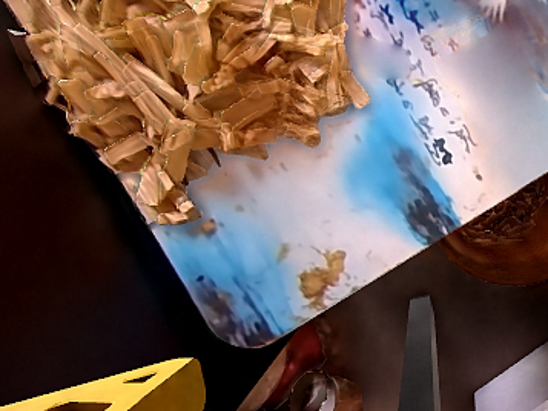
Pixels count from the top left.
Q1. Work out how far point 214,78 is from the camera's viewpoint. In mm, please. Just the number.
A1. 314

Q2. What's nearer the camera in this picture, point 132,46 or point 502,378?
A2. point 132,46

Q3. Camera distance of point 336,39? In mm, please. Just the number.
A3. 302

Q4. whether point 177,138 is farther from the viewer than point 545,350
A4. no

Q5. Report the depth value at point 321,25. In mm, please. Just the number.
A5. 310

